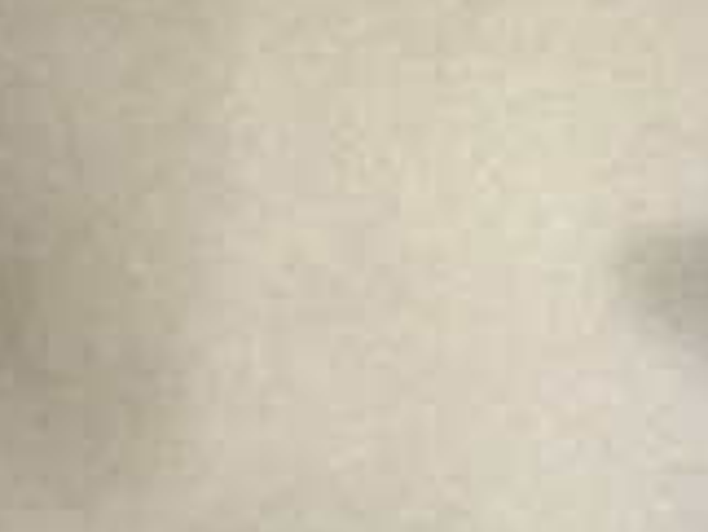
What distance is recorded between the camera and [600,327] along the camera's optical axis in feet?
0.756

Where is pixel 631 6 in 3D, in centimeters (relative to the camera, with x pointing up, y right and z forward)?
(2.8, 3.0, 23.6)

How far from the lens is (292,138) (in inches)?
9.12

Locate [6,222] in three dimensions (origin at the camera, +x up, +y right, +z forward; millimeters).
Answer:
(5, -36, 229)

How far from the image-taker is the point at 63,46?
0.232m

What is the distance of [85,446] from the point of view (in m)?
0.226

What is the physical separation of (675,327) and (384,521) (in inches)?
1.45

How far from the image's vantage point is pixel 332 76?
233 mm

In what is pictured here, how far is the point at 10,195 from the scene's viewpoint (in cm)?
22.9

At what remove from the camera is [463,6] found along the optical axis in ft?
0.770

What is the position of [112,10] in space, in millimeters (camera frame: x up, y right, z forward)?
(27, -26, 233)

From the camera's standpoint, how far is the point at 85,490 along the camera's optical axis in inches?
8.87

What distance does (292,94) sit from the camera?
232mm
